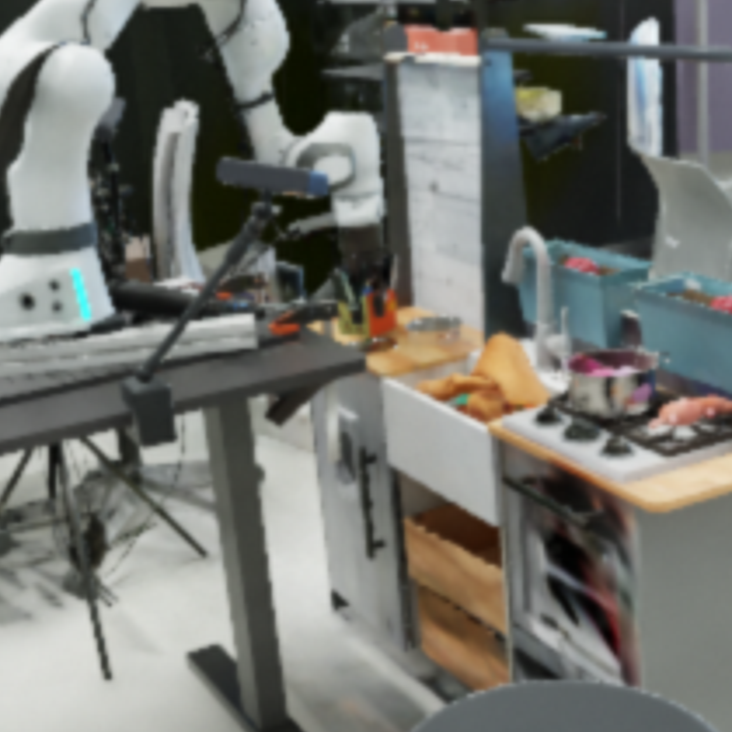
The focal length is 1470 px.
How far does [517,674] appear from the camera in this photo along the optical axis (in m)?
2.244

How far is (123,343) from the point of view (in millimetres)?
2056

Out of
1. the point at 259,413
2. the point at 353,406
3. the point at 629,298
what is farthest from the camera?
the point at 259,413

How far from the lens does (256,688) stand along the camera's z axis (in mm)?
2371

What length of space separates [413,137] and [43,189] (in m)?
0.873

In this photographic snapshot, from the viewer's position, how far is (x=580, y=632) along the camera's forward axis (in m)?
2.071

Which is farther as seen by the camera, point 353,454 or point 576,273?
point 353,454

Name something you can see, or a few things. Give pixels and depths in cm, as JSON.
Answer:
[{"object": "tripod stand", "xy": [88, 542], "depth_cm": 294.3}, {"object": "silver pot", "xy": [587, 388], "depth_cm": 199.3}]

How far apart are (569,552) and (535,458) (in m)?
0.139

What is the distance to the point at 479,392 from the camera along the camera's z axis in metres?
2.295

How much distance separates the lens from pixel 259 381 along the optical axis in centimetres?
196.7

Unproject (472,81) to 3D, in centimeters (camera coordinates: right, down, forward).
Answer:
(17.5, -47.0, 247.4)

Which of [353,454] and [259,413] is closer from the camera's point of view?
[353,454]

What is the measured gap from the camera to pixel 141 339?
2058 millimetres

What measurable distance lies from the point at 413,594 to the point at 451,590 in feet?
0.598

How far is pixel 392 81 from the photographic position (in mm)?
2688

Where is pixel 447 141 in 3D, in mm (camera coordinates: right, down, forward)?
(141, -389, 2586)

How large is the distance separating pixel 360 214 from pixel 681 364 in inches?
23.85
